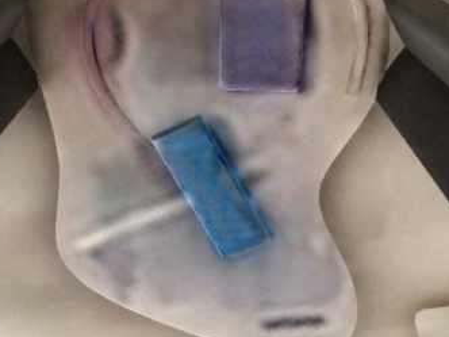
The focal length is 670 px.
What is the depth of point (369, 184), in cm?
14.8
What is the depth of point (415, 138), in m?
0.100
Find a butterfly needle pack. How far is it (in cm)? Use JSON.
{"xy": [177, 117], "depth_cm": 12.3}
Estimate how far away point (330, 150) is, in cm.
12.7
